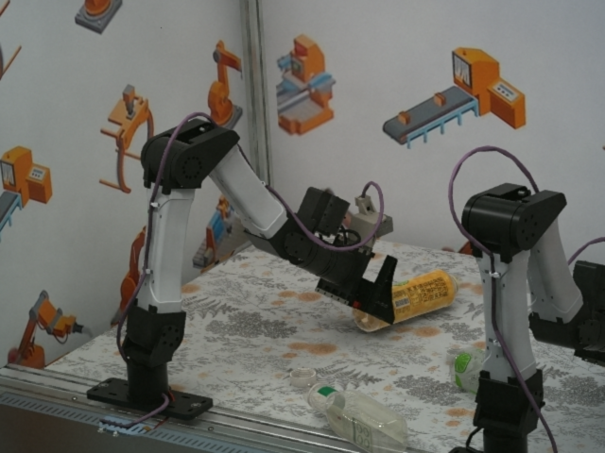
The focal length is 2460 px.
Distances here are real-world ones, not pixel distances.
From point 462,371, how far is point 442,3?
755mm

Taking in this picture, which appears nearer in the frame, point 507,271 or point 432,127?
point 507,271

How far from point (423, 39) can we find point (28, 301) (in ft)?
2.724

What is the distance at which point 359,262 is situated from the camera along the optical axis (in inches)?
155.56

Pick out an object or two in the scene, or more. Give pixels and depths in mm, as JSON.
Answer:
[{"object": "yellow bottle", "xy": [426, 291], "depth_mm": 4047}, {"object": "white bottle cap", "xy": [309, 376], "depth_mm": 3865}]

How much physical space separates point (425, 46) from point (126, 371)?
805 mm

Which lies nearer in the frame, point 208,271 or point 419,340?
point 419,340

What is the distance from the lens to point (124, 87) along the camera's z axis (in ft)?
13.629

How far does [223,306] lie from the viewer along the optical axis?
4.168 m

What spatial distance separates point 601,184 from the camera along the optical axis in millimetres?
4161

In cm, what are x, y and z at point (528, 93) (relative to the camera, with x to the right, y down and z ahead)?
(38.5, -22.6, 418.0)

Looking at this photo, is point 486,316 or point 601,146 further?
point 601,146

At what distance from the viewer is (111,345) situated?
4.038 metres

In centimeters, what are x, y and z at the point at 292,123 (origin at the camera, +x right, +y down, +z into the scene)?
(-1.8, -18.8, 447.3)

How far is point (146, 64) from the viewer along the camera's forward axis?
4.200 m

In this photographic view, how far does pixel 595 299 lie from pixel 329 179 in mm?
1021

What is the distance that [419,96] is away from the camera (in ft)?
14.120

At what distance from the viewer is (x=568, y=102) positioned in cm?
414.3
